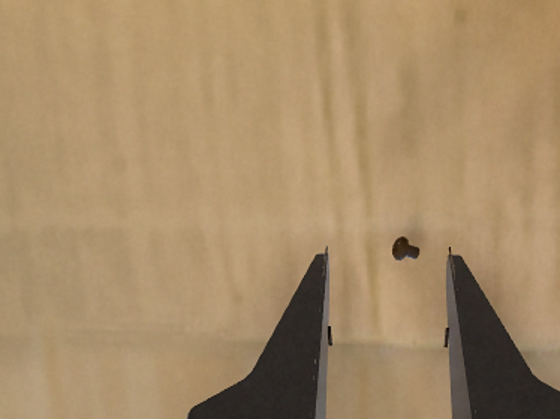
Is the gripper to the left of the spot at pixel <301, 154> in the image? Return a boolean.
False
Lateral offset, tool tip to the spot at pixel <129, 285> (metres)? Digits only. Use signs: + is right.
-0.040
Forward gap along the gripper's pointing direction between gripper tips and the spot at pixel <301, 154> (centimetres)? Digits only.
1.5
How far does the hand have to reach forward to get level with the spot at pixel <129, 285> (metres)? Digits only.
0.008
